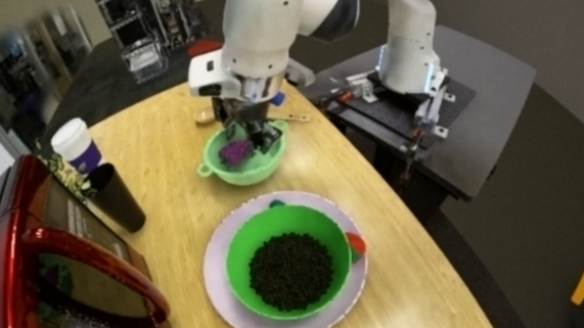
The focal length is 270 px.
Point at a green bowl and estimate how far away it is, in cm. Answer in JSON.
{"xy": [244, 242], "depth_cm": 37.8}
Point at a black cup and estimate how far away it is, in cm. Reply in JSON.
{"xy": [121, 204], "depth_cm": 41.4}
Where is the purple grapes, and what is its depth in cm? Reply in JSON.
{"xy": [231, 152], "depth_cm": 51.0}
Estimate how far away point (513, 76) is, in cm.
74.6
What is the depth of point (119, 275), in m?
0.21
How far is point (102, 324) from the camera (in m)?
0.19
